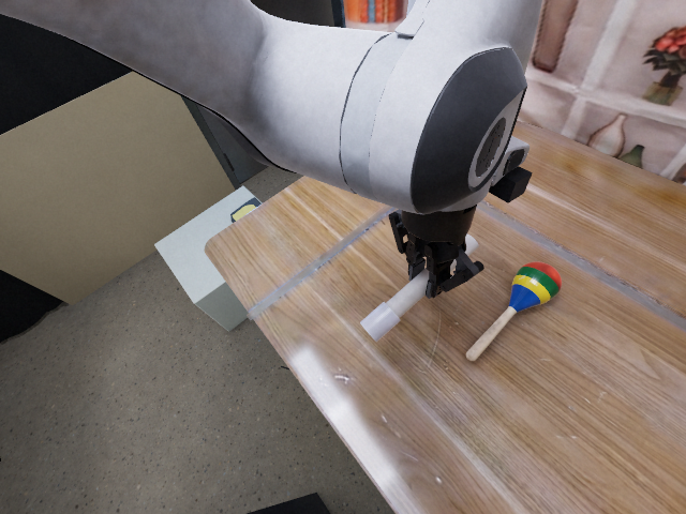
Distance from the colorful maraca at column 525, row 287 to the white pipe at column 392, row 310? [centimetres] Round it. approximately 21 cm
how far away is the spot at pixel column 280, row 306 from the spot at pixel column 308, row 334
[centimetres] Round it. approximately 8 cm
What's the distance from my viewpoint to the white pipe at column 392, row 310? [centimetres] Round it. approximately 42 cm
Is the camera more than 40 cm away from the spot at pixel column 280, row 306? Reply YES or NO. YES
